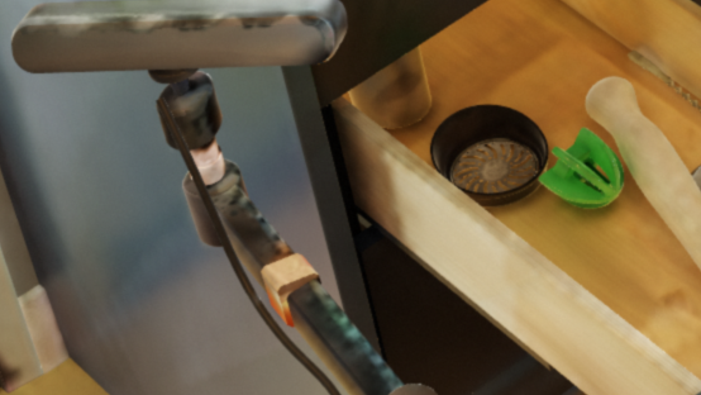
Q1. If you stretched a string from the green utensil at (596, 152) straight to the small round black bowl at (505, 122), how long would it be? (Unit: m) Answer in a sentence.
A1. The straight-line distance between the green utensil at (596, 152) and the small round black bowl at (505, 122) is 0.11 meters.

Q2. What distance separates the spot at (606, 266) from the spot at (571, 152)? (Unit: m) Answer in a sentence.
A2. Measured in 3D, the distance from the spot at (606, 266) to the spot at (571, 152) is 0.09 meters.

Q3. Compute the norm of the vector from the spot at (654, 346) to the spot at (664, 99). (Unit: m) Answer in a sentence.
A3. The spot at (654, 346) and the spot at (664, 99) are 0.36 meters apart.

